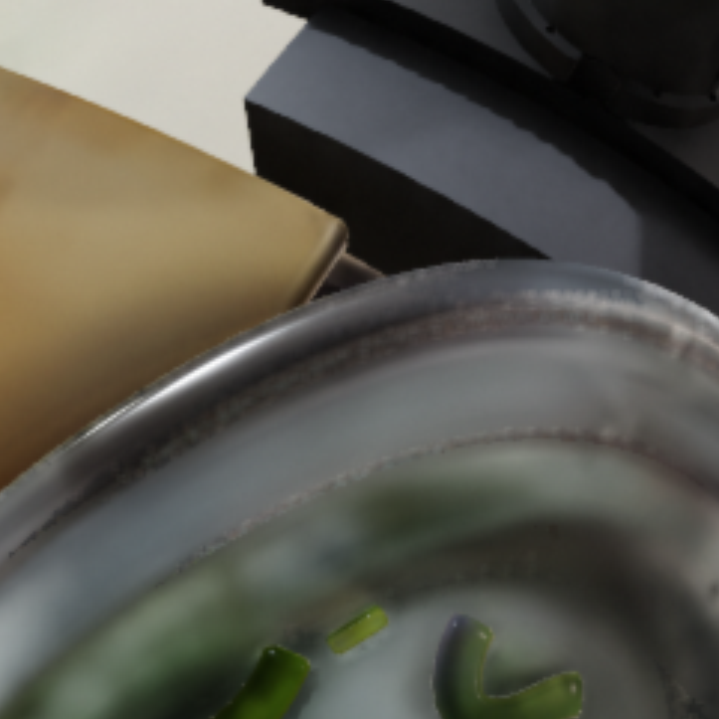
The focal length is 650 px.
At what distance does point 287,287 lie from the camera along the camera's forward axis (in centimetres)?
12.2

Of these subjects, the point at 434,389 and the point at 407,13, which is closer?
the point at 434,389

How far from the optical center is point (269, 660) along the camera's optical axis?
11.0 cm

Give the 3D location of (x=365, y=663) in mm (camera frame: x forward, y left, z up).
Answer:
(115, -2, -58)

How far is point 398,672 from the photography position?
0.378 ft

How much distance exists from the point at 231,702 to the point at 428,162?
0.403 ft

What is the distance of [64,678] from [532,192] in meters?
0.140

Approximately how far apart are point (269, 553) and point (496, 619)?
0.049 m

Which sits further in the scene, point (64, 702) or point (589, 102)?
point (589, 102)

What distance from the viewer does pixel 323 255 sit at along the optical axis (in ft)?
0.407

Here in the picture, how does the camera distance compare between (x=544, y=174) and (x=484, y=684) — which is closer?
(x=484, y=684)

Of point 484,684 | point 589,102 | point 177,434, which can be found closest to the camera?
point 177,434

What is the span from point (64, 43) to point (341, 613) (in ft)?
5.275

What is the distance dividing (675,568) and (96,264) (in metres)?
0.130

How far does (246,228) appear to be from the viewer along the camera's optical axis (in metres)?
0.124

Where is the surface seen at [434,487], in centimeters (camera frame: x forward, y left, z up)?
(10.8, -1.3, -2.1)

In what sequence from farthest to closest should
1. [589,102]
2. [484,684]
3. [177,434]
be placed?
[589,102], [484,684], [177,434]

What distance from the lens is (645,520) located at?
0.115m

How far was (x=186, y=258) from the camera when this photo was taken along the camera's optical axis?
12.2 centimetres

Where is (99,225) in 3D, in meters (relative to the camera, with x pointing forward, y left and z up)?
(0.123, 0.051, 0.028)

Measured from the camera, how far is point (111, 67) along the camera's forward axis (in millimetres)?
1309

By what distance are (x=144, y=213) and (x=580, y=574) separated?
11.3 centimetres

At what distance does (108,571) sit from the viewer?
0.090 metres
